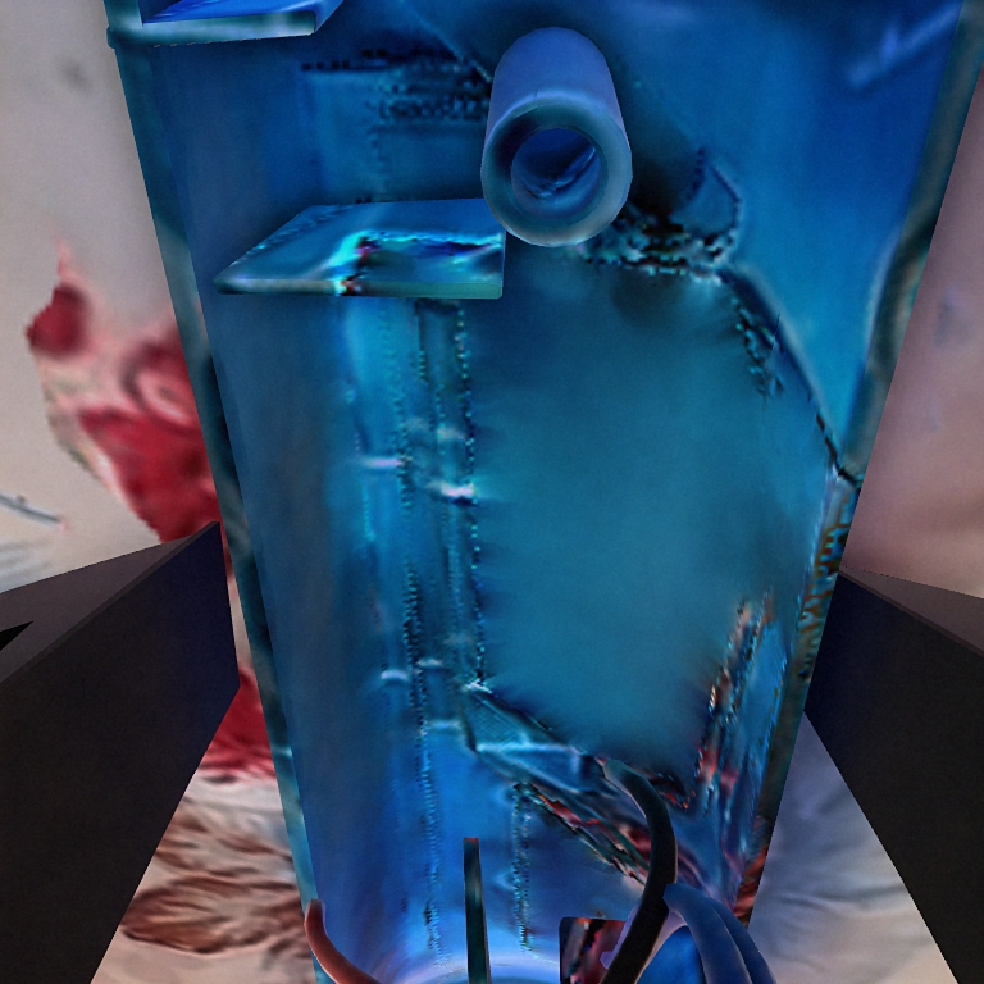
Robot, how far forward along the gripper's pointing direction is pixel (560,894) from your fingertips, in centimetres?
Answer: 1.3 centimetres
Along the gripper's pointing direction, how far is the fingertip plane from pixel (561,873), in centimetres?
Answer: 1.3 centimetres
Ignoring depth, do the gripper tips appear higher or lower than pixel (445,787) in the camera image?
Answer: higher
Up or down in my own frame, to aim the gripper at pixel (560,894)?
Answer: down
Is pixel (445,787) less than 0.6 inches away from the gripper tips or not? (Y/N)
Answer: N
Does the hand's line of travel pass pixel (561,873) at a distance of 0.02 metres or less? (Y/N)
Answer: N
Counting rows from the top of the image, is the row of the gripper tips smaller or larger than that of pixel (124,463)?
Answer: larger
